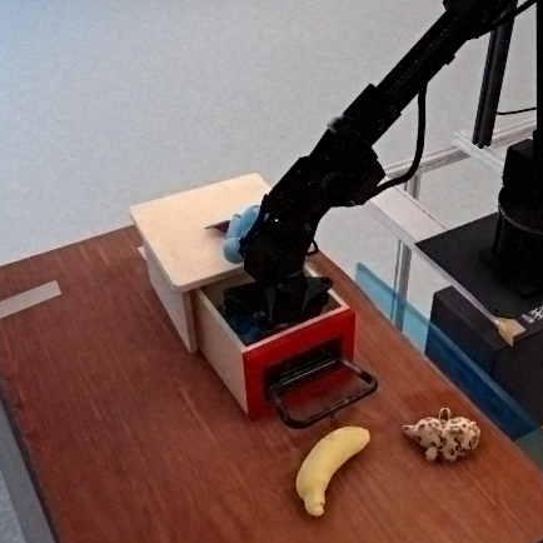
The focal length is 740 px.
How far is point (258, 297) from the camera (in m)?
0.66
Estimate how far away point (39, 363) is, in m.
0.76
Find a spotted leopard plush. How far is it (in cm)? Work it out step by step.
Pixel: (453, 446)
Endpoints: (423, 445), (475, 422)
Apparent span = √((475 - 423)² + (445 - 422)²) = 57 px
True span ≈ 5.2 cm
Depth = focal length × true span / apparent span = 740 × 5.2 / 57 = 67.5 cm
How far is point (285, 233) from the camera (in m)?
0.59
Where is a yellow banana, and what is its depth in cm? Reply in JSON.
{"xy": [319, 456], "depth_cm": 63.8}
